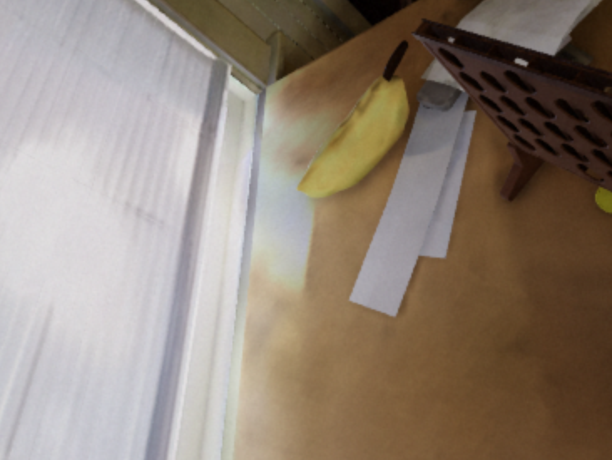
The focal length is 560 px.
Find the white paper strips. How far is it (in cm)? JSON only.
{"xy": [382, 285], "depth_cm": 65.6}
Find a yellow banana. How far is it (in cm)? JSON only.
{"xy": [372, 138], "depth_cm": 72.8}
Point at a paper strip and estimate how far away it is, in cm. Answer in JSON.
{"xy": [440, 228], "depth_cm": 64.1}
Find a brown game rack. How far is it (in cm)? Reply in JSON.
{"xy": [571, 89], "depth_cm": 34.4}
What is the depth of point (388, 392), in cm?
59.1
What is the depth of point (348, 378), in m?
0.633
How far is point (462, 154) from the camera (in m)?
0.668
